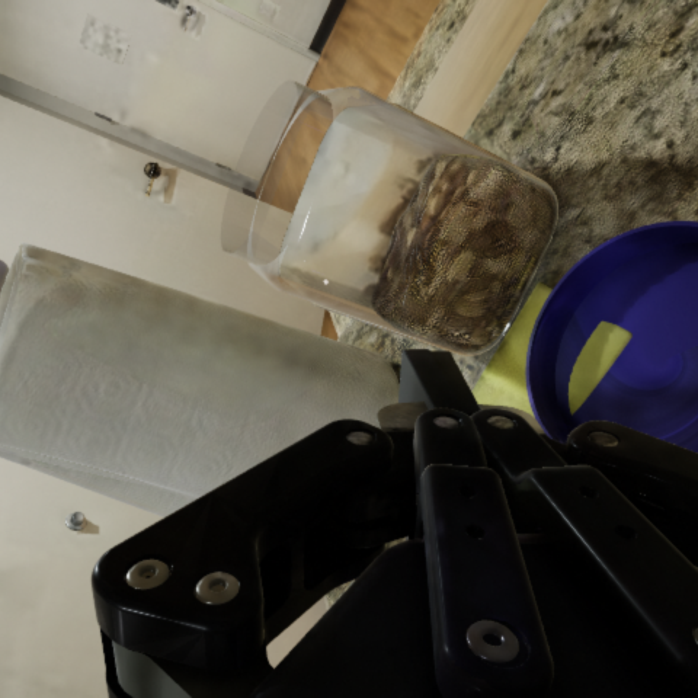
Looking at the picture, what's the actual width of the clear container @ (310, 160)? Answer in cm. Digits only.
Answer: 11.4
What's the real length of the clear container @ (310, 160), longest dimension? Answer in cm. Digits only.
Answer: 20.1
